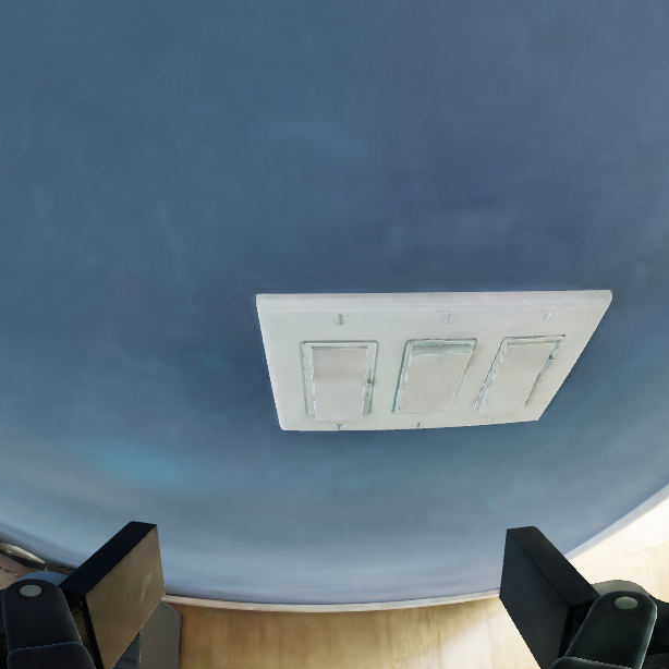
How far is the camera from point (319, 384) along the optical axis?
0.234 metres

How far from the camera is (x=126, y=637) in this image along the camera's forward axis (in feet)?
0.276

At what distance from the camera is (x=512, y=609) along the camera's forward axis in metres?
0.096

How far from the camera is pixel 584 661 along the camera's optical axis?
0.152 feet

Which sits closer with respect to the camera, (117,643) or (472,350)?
(117,643)

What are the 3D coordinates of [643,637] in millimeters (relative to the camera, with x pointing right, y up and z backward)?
(45, -48, -51)

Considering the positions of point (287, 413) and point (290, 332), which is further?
point (287, 413)

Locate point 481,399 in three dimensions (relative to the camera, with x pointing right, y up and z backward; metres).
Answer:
(0.080, -0.037, -0.252)

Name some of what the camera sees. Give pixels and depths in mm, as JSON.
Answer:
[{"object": "wall light switch", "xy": [365, 320], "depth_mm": 200}, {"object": "light switch rocker", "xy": [343, 394], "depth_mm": 241}]

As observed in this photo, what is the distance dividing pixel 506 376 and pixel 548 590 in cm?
16.4

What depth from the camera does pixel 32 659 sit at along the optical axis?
0.044 m

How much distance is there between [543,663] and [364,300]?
148 mm

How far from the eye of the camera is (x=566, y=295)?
0.195 metres

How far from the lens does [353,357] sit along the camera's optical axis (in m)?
0.217

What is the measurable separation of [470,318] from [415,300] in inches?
1.05

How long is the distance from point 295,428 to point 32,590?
214 millimetres

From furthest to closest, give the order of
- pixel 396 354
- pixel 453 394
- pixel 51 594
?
1. pixel 453 394
2. pixel 396 354
3. pixel 51 594

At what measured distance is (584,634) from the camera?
56 millimetres
